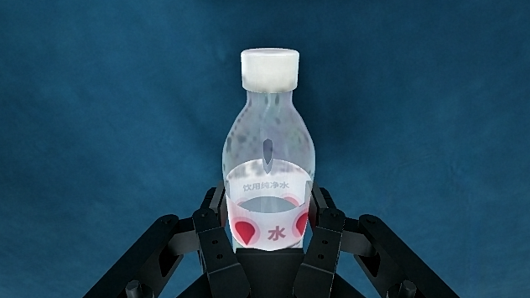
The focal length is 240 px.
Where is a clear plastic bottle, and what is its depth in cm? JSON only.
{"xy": [267, 133], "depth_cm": 12.6}
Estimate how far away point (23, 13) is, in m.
0.142
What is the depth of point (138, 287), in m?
0.089
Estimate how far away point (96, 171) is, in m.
0.201
